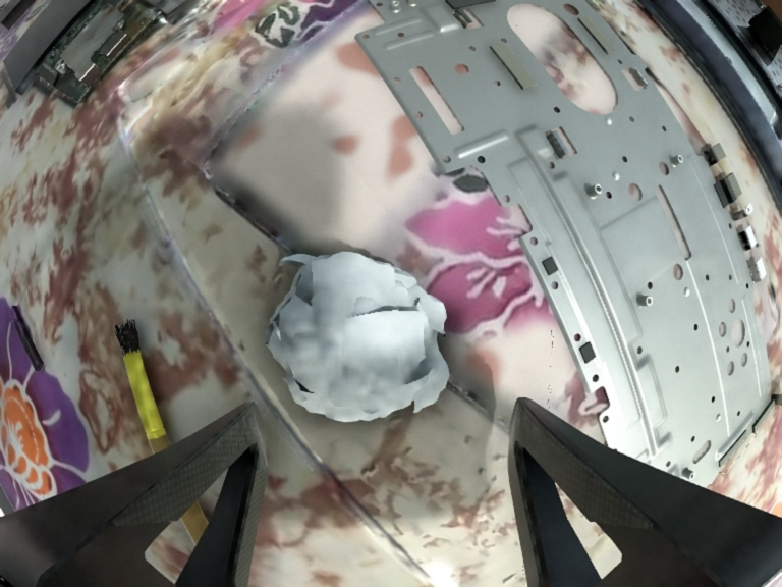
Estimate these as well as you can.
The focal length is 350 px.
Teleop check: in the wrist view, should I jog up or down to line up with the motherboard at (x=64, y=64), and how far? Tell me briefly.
Target offset 5.7 in up.
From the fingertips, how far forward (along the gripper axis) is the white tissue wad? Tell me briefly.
Roughly 0.2 in ahead of the tips.
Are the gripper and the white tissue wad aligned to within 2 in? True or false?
True
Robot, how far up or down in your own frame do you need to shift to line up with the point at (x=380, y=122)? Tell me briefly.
Target offset 3.1 in up.
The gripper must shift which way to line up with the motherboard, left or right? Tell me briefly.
Should be left.
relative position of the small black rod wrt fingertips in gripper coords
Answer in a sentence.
The fingertips need to go 7.0 in to the left, 0.4 in up and 0.7 in forward.
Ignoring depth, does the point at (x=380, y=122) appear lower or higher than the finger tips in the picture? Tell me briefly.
In the picture, the point at (x=380, y=122) appears higher than the finger tips.
